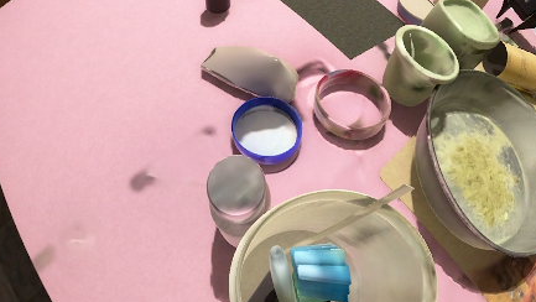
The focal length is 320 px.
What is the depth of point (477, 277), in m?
0.307
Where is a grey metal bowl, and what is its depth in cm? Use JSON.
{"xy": [477, 98], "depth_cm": 35.4}
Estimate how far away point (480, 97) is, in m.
0.351
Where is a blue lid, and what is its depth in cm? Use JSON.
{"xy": [276, 134], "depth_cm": 32.7}
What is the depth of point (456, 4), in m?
0.321
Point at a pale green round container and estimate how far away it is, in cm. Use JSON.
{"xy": [405, 76], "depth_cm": 31.3}
